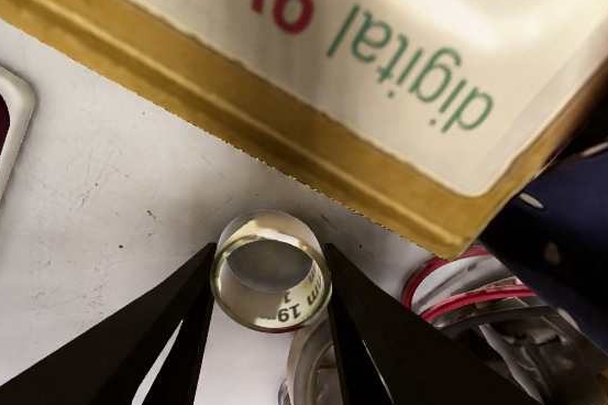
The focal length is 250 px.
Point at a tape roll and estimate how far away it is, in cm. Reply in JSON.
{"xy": [250, 228], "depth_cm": 9.1}
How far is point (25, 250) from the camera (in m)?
0.117
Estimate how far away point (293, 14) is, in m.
0.038
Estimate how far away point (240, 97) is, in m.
0.042
